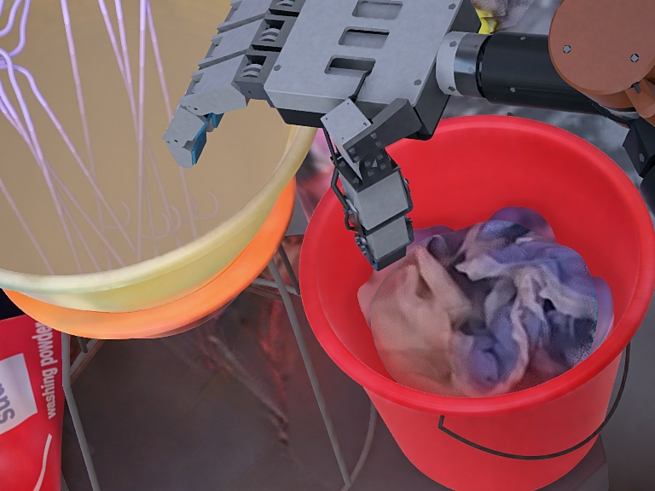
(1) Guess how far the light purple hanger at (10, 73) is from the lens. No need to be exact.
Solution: 1.6 m.
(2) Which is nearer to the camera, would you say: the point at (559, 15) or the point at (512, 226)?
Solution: The point at (559, 15) is nearer the lens.
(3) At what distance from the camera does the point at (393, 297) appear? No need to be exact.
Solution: Roughly 1.9 m from the viewpoint.
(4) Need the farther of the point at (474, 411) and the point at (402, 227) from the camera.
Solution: It's the point at (474, 411).
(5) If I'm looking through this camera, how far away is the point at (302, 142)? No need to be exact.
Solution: 1.5 m, roughly.
